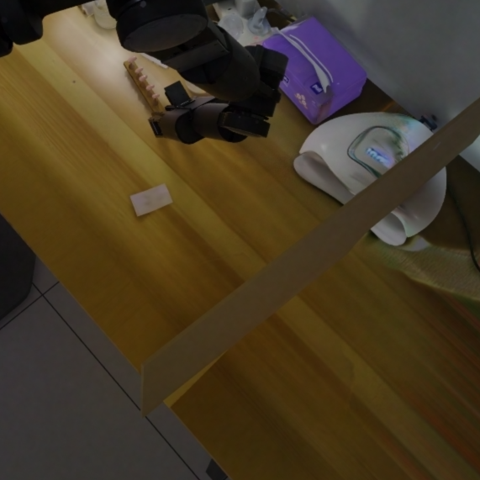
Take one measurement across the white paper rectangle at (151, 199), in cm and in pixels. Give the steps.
Real span ≈ 6.0 cm
Endpoints: (133, 206), (168, 193)
Span in the image = √((168 - 133)² + (206 - 193)²) = 37 px
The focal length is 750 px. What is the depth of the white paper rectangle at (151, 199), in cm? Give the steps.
Depth = focal length × real span / span in the image = 750 × 6.0 / 37 = 121.6 cm
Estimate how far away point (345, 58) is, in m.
1.232
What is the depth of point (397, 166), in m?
0.744
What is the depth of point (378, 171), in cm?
110.1
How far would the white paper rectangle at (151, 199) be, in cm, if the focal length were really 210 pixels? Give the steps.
Depth = focal length × real span / span in the image = 210 × 6.0 / 37 = 34.1 cm
